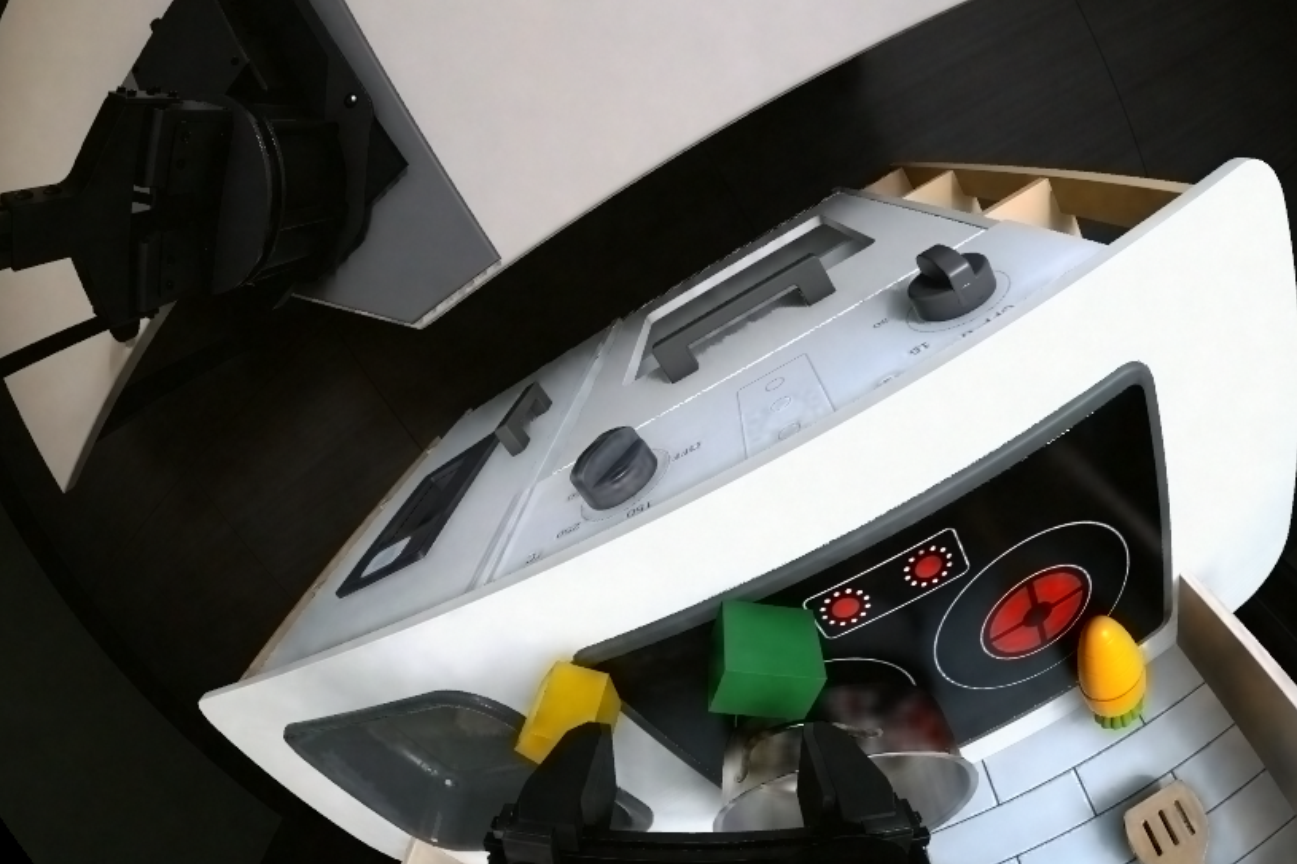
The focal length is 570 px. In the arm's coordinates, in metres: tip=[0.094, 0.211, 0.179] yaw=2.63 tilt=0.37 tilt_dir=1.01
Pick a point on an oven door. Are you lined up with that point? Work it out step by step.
Oven door: at (720, 341)
Where the gripper would land: (706, 577)
Gap right in the picture ~ 0.010 m
Gap up in the picture ~ 0.032 m
Picture right, in the arm's axes = (cos(yaw), sin(yaw)) = (cos(2.63), sin(2.63)) = (-0.872, 0.490)
Picture up, in the arm's axes = (-sin(yaw), cos(yaw)) = (-0.490, -0.872)
Move = gap right * picture right + gap up * picture up = 0.010 * (-0.872, 0.490) + 0.032 * (-0.490, -0.872) = (-0.024, -0.023) m
New position = tip + move = (0.094, 0.211) + (-0.024, -0.023) = (0.070, 0.188) m
Distance to move = sqrt((-0.024)**2 + (-0.023)**2) = 0.033 m
Lined up (within 0.02 m)? 0.033 >= 0.02, so no
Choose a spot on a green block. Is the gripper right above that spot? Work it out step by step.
Green block: at (774, 645)
Where the gripper would land: (706, 577)
Gap right in the picture ~ 0.024 m
Gap up in the picture ~ -0.012 m
Picture right, in the arm's axes = (cos(yaw), sin(yaw)) = (cos(2.63), sin(2.63)) = (-0.872, 0.490)
Picture up, in the arm's axes = (-sin(yaw), cos(yaw)) = (-0.490, -0.872)
Move = gap right * picture right + gap up * picture up = 0.024 * (-0.872, 0.490) + (-0.012) * (-0.490, -0.872) = (-0.015, 0.022) m
New position = tip + move = (0.094, 0.211) + (-0.015, 0.022) = (0.079, 0.233) m
Distance to move = sqrt((-0.015)**2 + 0.022**2) = 0.027 m
Lined up (within 0.02 m)? 0.027 >= 0.02, so no
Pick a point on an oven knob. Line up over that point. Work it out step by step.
Oven knob: at (600, 470)
Where the gripper would land: (706, 577)
Gap right in the picture ~ -0.049 m
Gap up in the picture ~ 0.016 m
Picture right, in the arm's axes = (cos(yaw), sin(yaw)) = (cos(2.63), sin(2.63)) = (-0.872, 0.490)
Picture up, in the arm's axes = (-sin(yaw), cos(yaw)) = (-0.490, -0.872)
Move = gap right * picture right + gap up * picture up = -0.049 * (-0.872, 0.490) + 0.016 * (-0.490, -0.872) = (0.035, -0.038) m
New position = tip + move = (0.094, 0.211) + (0.035, -0.038) = (0.129, 0.173) m
Distance to move = sqrt(0.035**2 + (-0.038)**2) = 0.052 m
Lined up before the move (within 0.02 m)? 0.052 >= 0.02, so no
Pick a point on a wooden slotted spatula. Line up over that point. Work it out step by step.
Wooden slotted spatula: at (1148, 810)
Where the gripper would land: (706, 577)
Gap right in the picture ~ 0.224 m
Gap up in the picture ~ -0.119 m
Picture right, in the arm's axes = (cos(yaw), sin(yaw)) = (cos(2.63), sin(2.63)) = (-0.872, 0.490)
Picture up, in the arm's axes = (-sin(yaw), cos(yaw)) = (-0.490, -0.872)
Move = gap right * picture right + gap up * picture up = 0.224 * (-0.872, 0.490) + (-0.119) * (-0.490, -0.872) = (-0.137, 0.214) m
New position = tip + move = (0.094, 0.211) + (-0.137, 0.214) = (-0.043, 0.425) m
Distance to move = sqrt((-0.137)**2 + 0.214**2) = 0.254 m
Lined up before the move (within 0.02 m)? 0.254 >= 0.02, so no
